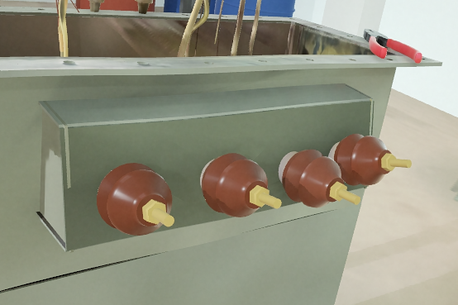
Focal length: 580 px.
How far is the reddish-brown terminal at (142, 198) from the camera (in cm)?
54.1
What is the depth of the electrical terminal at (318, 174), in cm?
70.2
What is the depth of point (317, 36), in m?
1.016
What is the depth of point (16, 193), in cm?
60.1
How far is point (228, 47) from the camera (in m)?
1.005
